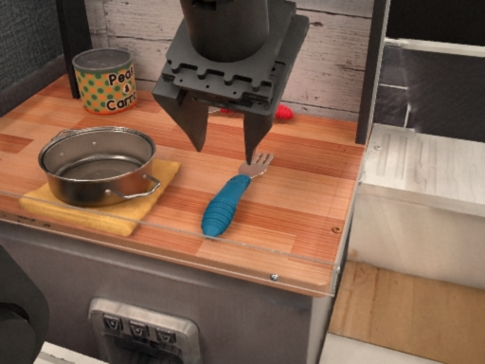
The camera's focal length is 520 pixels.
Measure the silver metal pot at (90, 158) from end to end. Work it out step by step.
Physical size ≈ 8.7 cm
Opposite edges: (45, 173), (152, 161)
Size in the image = √((152 - 45)² + (173 - 161)²) = 108 px
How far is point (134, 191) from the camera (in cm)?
44.6
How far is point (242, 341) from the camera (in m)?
0.480
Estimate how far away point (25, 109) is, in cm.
62.2
